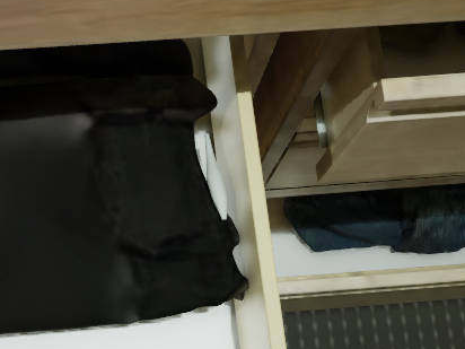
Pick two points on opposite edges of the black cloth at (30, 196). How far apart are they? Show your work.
Real size ≈ 22.7 cm
Edges: (13, 76), (49, 330)
Size in pixels = √((49 - 13)² + (330 - 76)²) = 257 px
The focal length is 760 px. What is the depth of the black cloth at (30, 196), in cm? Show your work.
Depth = focal length · real size / size in pixels = 760 · 22.7 / 257 = 67.1 cm
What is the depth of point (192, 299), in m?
0.66
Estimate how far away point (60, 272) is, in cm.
66.0
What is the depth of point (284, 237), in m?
1.26
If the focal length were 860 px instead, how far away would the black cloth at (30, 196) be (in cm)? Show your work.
Depth = focal length · real size / size in pixels = 860 · 22.7 / 257 = 76.0 cm
